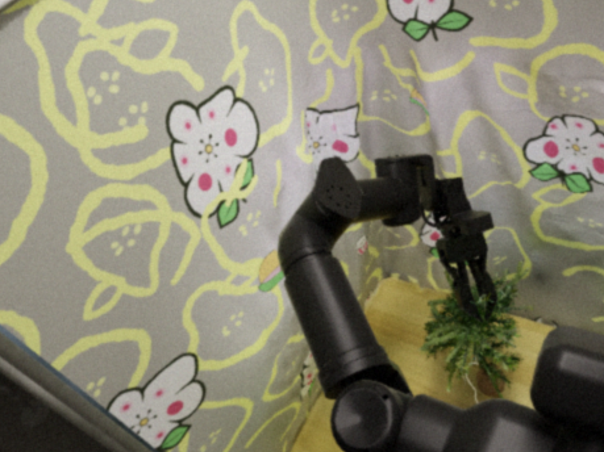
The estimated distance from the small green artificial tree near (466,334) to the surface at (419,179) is 32.0 cm.
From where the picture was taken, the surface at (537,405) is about 50.8 cm away.
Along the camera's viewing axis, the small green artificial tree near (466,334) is 109.1 cm out.
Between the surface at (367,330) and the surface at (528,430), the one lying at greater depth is the surface at (367,330).
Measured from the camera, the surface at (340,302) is 71.6 cm away.
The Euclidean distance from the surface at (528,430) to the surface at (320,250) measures 34.1 cm.
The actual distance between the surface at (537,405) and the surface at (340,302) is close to 27.6 cm.
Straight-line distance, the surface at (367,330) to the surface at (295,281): 11.6 cm.
